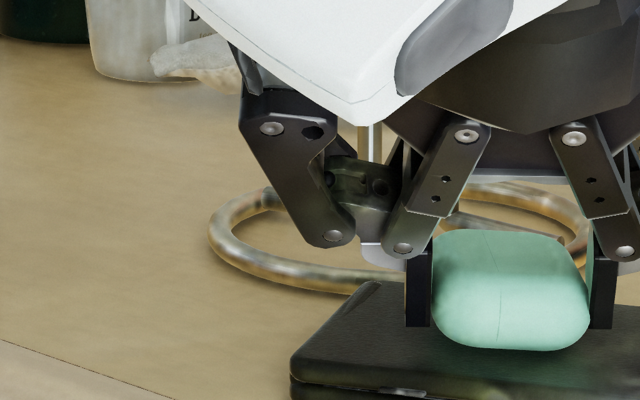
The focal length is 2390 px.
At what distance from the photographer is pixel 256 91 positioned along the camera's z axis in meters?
0.574

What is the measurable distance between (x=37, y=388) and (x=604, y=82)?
220 mm

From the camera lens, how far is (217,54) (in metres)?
1.001

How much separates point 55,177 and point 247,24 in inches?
17.35

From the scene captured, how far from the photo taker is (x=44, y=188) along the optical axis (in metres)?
0.891

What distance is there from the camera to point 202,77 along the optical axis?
100.3 centimetres

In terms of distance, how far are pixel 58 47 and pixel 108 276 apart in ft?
1.250

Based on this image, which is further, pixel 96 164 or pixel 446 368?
pixel 96 164

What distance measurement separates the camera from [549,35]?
20.43 inches

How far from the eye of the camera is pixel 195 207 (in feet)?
2.842

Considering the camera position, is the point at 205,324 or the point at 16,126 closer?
the point at 205,324

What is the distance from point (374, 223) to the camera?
629mm

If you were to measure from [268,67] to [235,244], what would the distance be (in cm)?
31.2

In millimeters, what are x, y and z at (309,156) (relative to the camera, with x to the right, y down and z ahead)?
(-3, -11, 596)

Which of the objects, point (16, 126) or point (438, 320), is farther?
point (16, 126)

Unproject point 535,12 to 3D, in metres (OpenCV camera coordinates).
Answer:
(0.044, -0.038, 0.490)

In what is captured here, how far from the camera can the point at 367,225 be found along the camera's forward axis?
630mm
